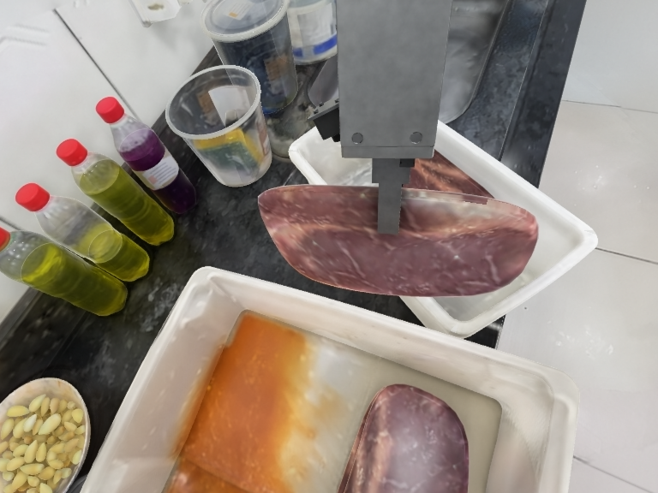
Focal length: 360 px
Compute the depth of the purple liquid bottle at (152, 172) in camera coordinates. No need to be exact. -> 0.51 meters
depth from camera for the yellow detergent bottle at (61, 274)
No need to be exact. -> 0.42 meters
Work out how far the raw steak at (445, 246) is from the open clear tub at (232, 146). No need to be exact. -> 0.37 meters
